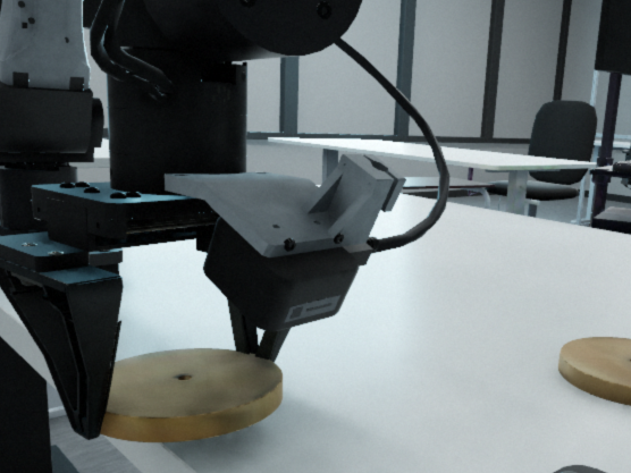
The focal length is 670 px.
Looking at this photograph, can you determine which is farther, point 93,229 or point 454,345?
point 454,345

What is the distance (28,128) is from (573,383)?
45.0 cm

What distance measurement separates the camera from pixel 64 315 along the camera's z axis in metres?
0.26

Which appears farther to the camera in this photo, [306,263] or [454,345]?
[454,345]

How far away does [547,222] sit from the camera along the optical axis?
3.233 feet

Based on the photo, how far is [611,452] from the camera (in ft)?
0.98

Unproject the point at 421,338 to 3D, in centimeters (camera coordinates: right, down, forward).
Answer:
(7.4, 7.1, 45.4)

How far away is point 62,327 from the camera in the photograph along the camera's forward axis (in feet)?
0.96

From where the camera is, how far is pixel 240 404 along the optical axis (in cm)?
28.8

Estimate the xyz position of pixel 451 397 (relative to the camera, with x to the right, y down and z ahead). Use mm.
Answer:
(75, 89, 359)

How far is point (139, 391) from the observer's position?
30.5cm

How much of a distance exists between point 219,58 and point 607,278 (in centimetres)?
52.2

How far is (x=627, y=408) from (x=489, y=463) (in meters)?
0.11

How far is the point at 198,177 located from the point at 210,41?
56 millimetres

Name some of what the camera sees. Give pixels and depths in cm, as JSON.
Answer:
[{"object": "light wooden disc", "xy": [168, 411], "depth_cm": 28.3}]

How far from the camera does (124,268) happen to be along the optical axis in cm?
63.1

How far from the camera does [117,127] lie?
282 millimetres

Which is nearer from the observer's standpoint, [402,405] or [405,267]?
[402,405]
